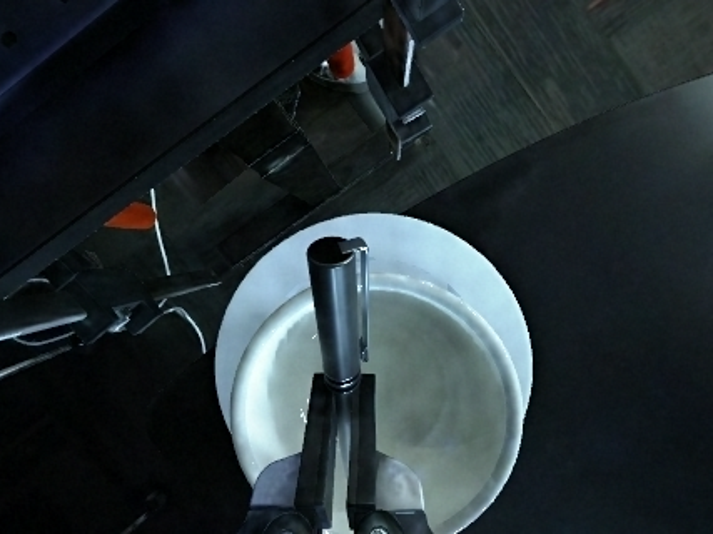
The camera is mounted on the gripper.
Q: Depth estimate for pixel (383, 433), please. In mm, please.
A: About 207 mm from the camera.
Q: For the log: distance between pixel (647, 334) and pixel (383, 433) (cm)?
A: Around 17.5 cm.
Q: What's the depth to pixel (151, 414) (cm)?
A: Close to 23.0 cm.
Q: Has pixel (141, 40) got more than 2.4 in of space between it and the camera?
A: yes
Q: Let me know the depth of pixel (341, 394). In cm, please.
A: It's about 10.5 cm away.
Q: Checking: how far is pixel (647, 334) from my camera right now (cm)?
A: Approximately 20.8 cm.
